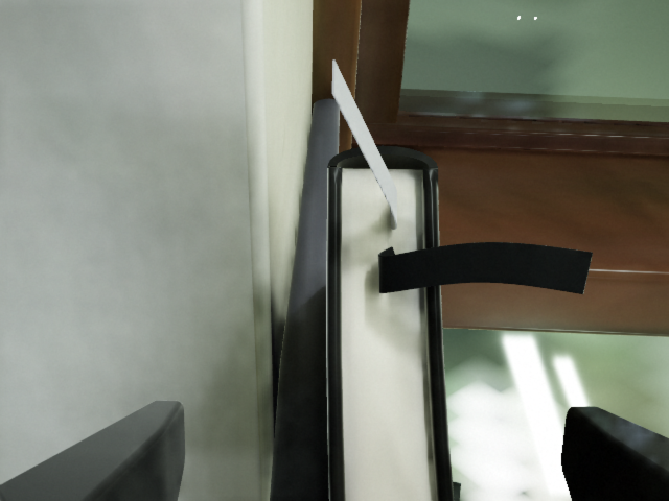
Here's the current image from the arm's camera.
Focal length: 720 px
**Could you check if the black book at (397, 304) is closer to the camera than 4.4cm? Reply YES or NO.**
NO

**Check: the point at (24, 32) nearer than 4.9cm to camera? Reply YES or NO.**
NO

**What's the range from the camera to the point at (432, 443) in centimetres? No need to be exact.**
roughly 10cm

**The point at (176, 177) and the point at (325, 199): which one is nearer to the camera?**
the point at (176, 177)

**Please tell me the depth of the point at (148, 363) as seen from the camera. (Unit: centimetres) No need to be exact.**
roughly 14cm

**what is distance of the point at (431, 278) to the camera
(Unit: centimetres) No need to be exact.**
roughly 9cm

